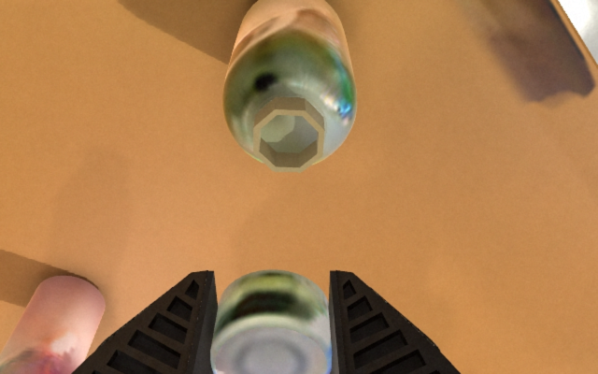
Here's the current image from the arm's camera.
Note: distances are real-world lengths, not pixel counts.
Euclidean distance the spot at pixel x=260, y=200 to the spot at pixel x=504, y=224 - 10.6 centimetres
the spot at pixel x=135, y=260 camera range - 25.0 centimetres
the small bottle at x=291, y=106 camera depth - 13.1 centimetres
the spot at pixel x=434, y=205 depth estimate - 23.4 centimetres
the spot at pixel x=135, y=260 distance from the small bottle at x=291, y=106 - 14.9 centimetres
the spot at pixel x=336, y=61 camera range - 14.2 centimetres
